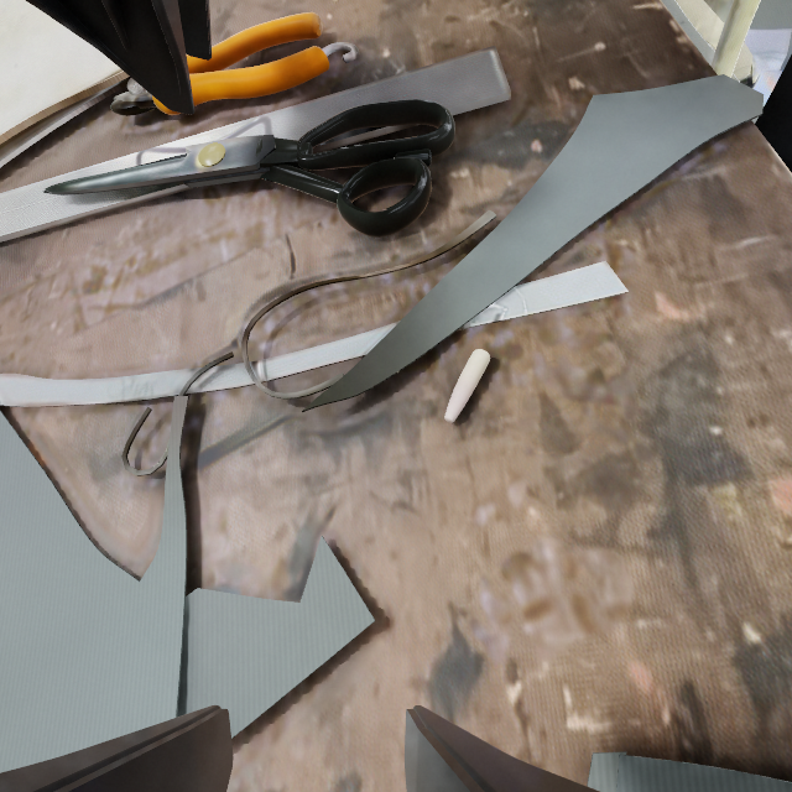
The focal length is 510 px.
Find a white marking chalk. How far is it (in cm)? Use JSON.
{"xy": [457, 402], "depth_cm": 21.6}
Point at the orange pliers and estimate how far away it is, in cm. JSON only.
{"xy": [284, 71], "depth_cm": 32.1}
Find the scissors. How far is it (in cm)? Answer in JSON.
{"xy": [241, 159], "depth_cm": 29.2}
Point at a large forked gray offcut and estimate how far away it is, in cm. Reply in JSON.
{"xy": [97, 649], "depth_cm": 21.3}
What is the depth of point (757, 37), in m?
1.352
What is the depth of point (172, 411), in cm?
25.8
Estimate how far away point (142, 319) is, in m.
0.288
